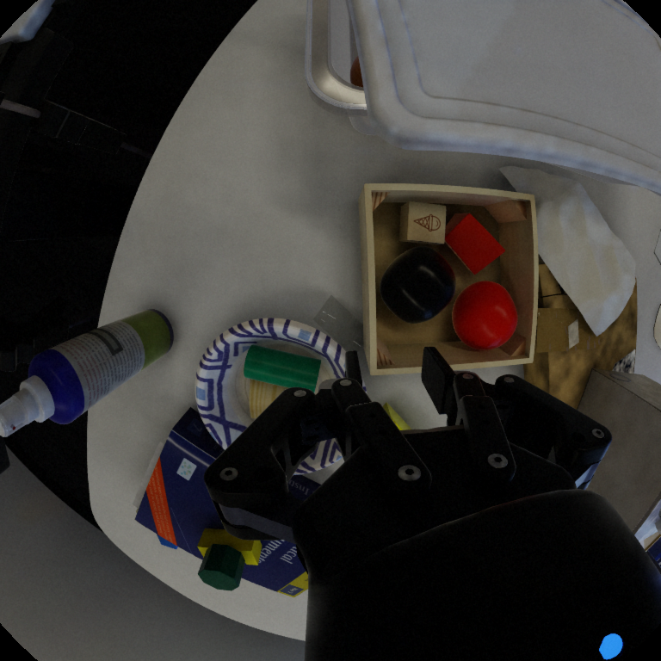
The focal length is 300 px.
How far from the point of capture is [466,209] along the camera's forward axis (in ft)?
0.741

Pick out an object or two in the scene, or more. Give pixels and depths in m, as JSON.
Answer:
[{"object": "spray bottle", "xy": [66, 367], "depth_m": 0.134}, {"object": "wooden picture cube", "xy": [429, 221], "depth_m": 0.203}, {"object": "red block", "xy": [480, 249], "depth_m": 0.209}, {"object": "white napkin", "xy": [609, 271], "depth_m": 0.176}, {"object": "green cylinder block", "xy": [301, 366], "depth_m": 0.237}]

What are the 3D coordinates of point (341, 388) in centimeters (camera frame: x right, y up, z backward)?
(0.4, -2.3, -11.8)

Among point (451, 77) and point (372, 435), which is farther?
point (451, 77)

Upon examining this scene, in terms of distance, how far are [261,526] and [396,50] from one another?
201 millimetres

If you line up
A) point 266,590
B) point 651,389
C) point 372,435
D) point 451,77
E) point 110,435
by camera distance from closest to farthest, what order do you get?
point 372,435 < point 451,77 < point 651,389 < point 110,435 < point 266,590

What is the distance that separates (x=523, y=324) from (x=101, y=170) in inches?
46.69

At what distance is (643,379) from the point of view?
191mm

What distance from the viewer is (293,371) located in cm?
23.5

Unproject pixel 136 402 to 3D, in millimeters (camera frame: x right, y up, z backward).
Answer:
(-221, -82, -291)

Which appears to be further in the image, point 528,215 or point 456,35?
point 528,215

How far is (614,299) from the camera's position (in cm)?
17.6

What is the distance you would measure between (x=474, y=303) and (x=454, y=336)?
0.052 m

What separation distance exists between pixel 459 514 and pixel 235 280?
241 mm

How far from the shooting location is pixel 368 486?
0.073 metres

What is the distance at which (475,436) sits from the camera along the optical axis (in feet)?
0.259

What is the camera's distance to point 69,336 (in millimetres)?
1097

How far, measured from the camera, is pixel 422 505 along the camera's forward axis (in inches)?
2.55
